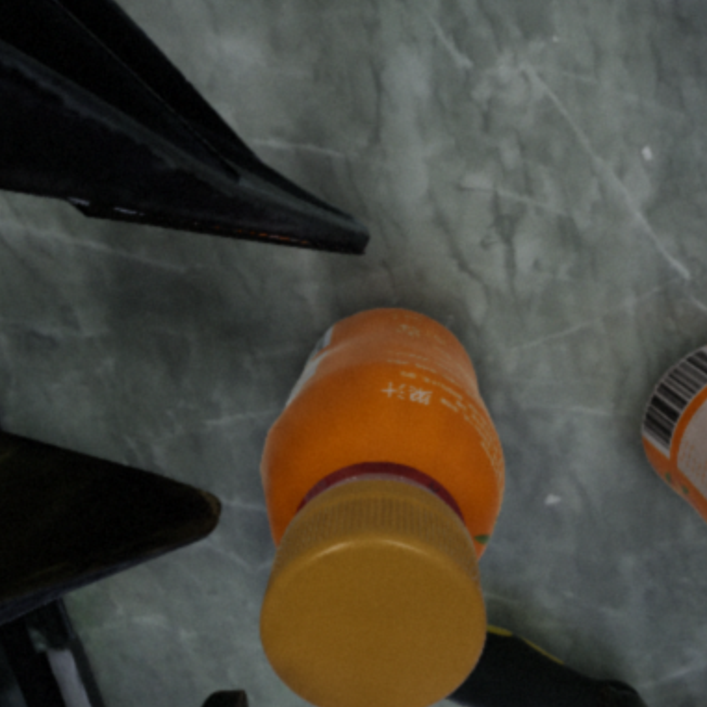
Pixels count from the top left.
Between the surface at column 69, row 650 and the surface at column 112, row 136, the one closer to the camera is the surface at column 112, row 136.
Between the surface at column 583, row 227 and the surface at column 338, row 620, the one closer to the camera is the surface at column 338, row 620.
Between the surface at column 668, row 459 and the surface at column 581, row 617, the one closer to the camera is the surface at column 668, row 459.
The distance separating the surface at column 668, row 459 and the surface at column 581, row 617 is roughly 10 cm.
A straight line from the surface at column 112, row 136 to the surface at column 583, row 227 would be 16 cm long.
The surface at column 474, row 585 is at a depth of 9 cm.
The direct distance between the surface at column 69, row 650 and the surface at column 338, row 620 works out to 22 cm.
